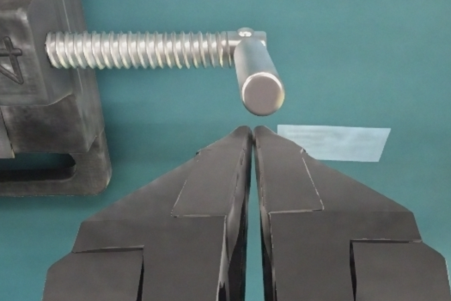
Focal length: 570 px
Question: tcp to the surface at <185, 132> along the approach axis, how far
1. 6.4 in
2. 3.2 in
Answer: 2. 3.2 in

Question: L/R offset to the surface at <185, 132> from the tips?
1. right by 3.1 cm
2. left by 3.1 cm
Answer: 2. left by 3.1 cm

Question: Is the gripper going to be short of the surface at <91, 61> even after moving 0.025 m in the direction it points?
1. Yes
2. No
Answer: 1. Yes

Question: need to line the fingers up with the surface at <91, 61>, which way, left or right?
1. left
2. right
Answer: 1. left

